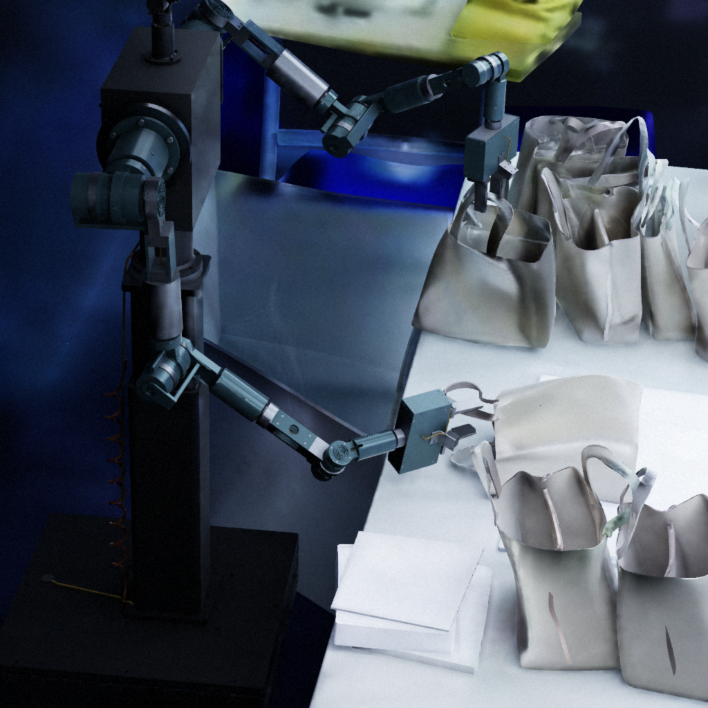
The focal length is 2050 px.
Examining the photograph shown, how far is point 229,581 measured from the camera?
433.6 centimetres

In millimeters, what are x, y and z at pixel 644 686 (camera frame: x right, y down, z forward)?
(466, 533, 3283)

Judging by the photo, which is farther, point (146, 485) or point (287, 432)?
point (146, 485)

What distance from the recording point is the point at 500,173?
3.990 m

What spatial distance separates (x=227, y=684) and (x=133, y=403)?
23.07 inches

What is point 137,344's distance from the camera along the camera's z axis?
392.1 cm

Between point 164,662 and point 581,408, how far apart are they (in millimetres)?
1004

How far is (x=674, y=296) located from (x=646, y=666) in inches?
47.07

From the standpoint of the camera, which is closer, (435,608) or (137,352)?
(435,608)

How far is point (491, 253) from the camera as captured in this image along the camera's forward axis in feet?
13.454

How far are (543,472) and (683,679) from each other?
0.589 m

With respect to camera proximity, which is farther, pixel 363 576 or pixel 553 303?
pixel 553 303

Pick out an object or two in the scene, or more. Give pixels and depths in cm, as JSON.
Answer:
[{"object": "white rectangular slab", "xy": [384, 570], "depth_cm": 345.0}, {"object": "beige tote bag", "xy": [508, 294], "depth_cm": 417.4}]

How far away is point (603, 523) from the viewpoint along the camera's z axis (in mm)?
3319

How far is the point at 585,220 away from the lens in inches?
172.05

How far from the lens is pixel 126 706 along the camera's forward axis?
408.1 centimetres

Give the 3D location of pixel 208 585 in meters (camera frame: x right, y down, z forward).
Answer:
(-0.305, 0.485, 4.297)

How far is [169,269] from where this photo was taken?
344.9 cm
